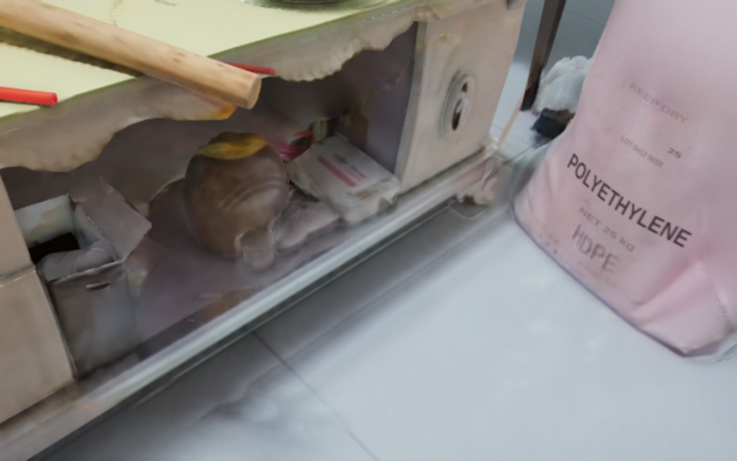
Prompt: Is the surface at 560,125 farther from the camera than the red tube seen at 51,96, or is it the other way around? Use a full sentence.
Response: Of the pair the surface at 560,125 and the red tube seen at 51,96, the one farther out is the surface at 560,125.

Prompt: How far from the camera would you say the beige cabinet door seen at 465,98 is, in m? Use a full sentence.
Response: The camera sees the beige cabinet door seen at 465,98 at a depth of 0.916 metres.

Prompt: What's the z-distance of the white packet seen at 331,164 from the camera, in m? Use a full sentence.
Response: The camera sees the white packet seen at 331,164 at a depth of 0.952 metres.

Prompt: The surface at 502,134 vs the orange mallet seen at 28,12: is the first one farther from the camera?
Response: yes

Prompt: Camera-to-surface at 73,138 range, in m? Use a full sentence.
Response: The surface at 73,138 has a depth from the camera of 0.476 metres.

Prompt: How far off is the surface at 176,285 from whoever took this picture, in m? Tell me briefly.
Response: The surface at 176,285 sits 0.797 metres from the camera.

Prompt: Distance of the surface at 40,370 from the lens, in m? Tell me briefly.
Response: The depth of the surface at 40,370 is 0.623 metres.

